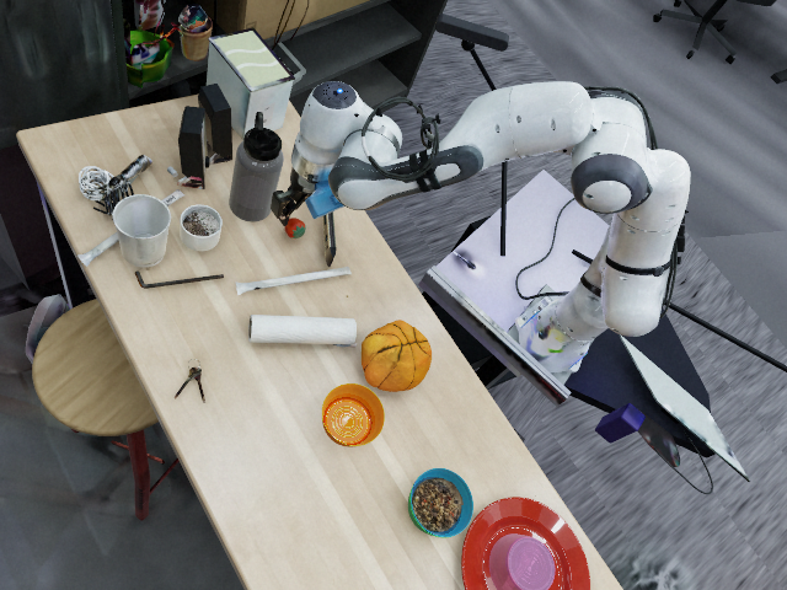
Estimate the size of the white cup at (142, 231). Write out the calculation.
Actual size ≈ 14.2 cm
Opposite edges: (142, 194), (142, 267)
Size in pixels = 267 - 194 = 73 px
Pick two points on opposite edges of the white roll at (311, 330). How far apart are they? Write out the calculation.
Actual size ≈ 20.7 cm
Opposite edges: (248, 327), (356, 333)
Size in pixels = √((356 - 248)² + (333 - 327)²) = 108 px
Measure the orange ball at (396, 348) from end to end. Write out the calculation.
Actual size ≈ 14.1 cm
Opposite edges: (396, 319), (396, 392)
Size in pixels = 392 - 319 = 73 px
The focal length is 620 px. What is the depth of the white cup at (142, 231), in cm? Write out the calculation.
Distance from the camera = focal length × actual size / size in pixels = 620 × 14.2 / 73 = 120.6 cm
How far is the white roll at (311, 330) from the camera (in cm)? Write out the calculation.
Distance from the camera = focal length × actual size / size in pixels = 620 × 20.7 / 108 = 118.8 cm
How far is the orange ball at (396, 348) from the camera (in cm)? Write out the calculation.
Distance from the camera = focal length × actual size / size in pixels = 620 × 14.1 / 73 = 119.8 cm
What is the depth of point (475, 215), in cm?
288.2
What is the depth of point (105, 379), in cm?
138.0
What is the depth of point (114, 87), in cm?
162.7
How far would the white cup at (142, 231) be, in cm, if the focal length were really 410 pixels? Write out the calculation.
Distance from the camera = focal length × actual size / size in pixels = 410 × 14.2 / 73 = 79.8 cm
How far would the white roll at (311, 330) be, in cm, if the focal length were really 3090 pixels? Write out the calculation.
Distance from the camera = focal length × actual size / size in pixels = 3090 × 20.7 / 108 = 592.2 cm
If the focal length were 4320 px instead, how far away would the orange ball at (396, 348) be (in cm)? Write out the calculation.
Distance from the camera = focal length × actual size / size in pixels = 4320 × 14.1 / 73 = 834.4 cm
